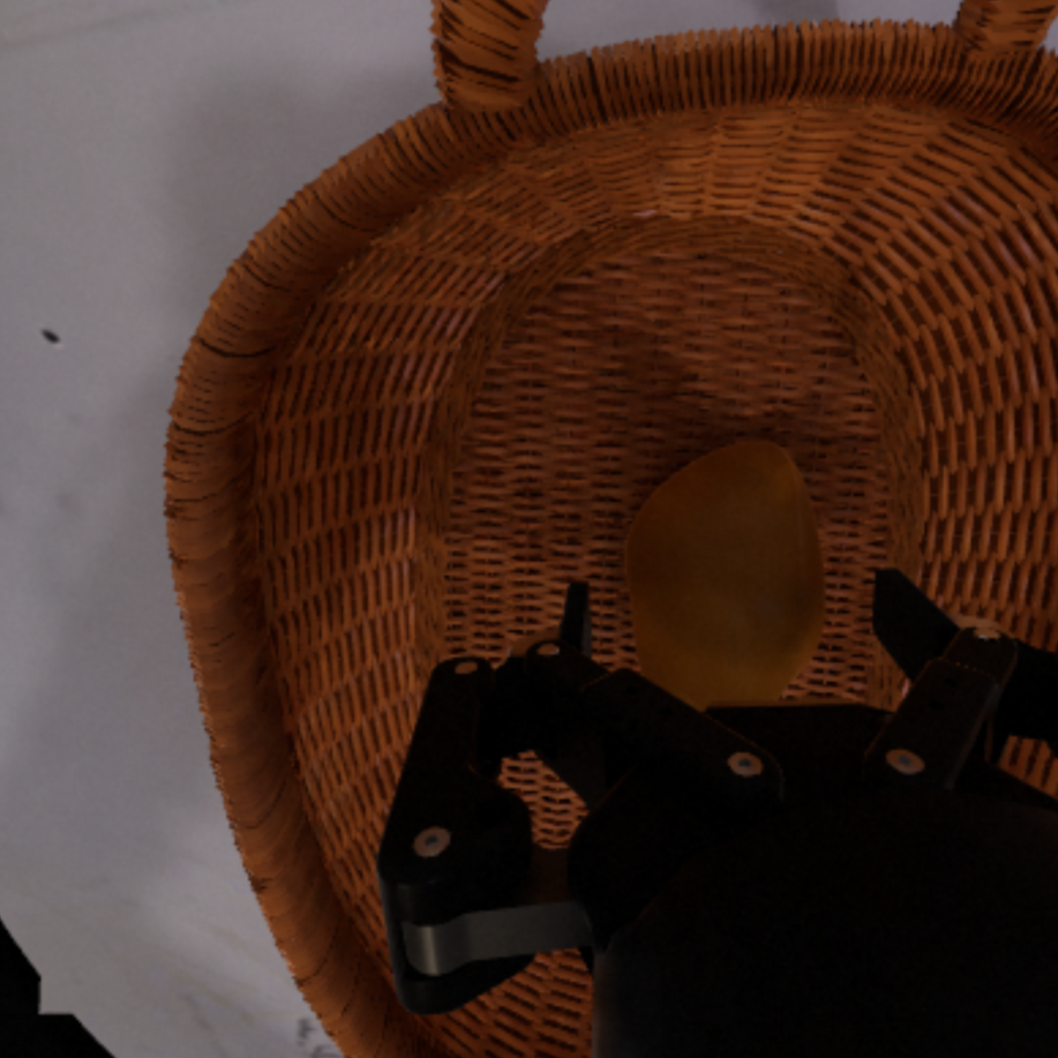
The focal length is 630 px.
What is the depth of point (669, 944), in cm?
6.7
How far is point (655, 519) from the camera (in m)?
0.188
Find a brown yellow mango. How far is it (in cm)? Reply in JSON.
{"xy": [753, 625], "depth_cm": 17.4}
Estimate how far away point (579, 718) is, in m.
0.131
